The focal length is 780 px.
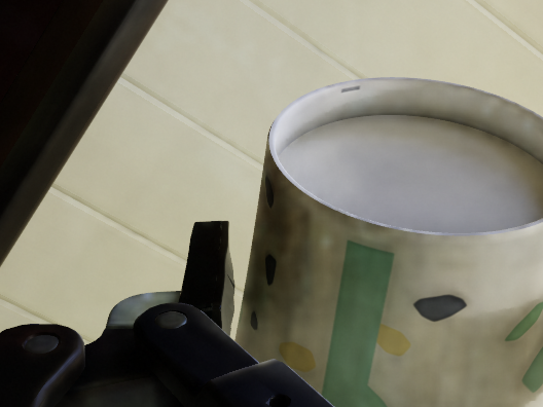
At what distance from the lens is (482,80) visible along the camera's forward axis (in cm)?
52.0

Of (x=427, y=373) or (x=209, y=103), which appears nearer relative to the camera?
(x=427, y=373)

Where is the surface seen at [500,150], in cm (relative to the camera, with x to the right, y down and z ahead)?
(4.8, -1.1, 16.3)

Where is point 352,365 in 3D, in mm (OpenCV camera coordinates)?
(14, 28, 136)

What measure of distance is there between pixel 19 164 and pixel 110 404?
9.8 centimetres

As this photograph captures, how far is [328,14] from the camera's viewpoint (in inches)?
19.34

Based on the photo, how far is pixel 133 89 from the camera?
0.488 m

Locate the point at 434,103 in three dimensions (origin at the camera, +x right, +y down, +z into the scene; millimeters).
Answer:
(36, -22, 172)

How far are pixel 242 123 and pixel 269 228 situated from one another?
367mm

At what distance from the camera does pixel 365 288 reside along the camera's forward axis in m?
0.128

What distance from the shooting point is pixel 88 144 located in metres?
0.494

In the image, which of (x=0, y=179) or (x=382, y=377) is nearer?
(x=382, y=377)

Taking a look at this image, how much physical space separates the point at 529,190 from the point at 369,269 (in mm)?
43

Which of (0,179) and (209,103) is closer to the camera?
(0,179)

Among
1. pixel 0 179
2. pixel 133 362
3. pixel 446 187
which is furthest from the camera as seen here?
pixel 0 179

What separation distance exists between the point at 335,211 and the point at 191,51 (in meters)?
0.377

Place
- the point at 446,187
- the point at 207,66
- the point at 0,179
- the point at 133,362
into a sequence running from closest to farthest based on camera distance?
the point at 133,362 → the point at 446,187 → the point at 0,179 → the point at 207,66

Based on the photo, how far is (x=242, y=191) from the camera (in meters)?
0.519

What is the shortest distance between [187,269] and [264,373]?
46 mm

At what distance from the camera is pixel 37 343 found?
0.377 feet

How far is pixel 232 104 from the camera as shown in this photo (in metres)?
0.500

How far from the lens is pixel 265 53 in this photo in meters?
0.493

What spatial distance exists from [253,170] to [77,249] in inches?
4.94
